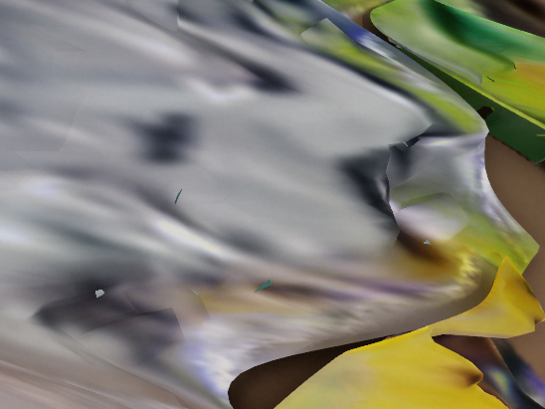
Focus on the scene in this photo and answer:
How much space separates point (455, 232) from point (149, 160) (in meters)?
0.110

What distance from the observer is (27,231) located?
0.233 meters

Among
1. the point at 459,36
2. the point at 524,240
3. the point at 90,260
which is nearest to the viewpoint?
the point at 90,260

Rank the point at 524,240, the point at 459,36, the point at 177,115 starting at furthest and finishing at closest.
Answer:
1. the point at 459,36
2. the point at 524,240
3. the point at 177,115

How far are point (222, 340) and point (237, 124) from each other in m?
0.072

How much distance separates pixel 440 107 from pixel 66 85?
0.129 metres

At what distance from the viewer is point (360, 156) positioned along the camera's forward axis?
26.7 cm

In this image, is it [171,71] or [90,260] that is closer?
[90,260]

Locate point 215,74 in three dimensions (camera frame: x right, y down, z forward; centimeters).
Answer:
(-1.9, -4.3, 25.9)

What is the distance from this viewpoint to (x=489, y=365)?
27.8cm

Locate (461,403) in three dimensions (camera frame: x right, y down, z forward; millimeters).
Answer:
(59, 62, 245)

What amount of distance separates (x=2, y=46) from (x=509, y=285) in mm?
186

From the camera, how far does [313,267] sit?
0.847ft

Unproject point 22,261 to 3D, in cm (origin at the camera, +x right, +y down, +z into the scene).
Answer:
(-7.6, 1.7, 22.9)

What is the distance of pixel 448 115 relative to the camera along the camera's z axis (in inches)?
10.97

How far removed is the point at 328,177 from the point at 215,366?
0.073 m

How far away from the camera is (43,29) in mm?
254

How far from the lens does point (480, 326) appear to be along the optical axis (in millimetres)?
255

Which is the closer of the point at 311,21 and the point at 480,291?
the point at 480,291

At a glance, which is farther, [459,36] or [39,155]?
[459,36]

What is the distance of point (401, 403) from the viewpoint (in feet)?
0.799

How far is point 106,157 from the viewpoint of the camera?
244 mm

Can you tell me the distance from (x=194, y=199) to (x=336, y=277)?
2.11 inches
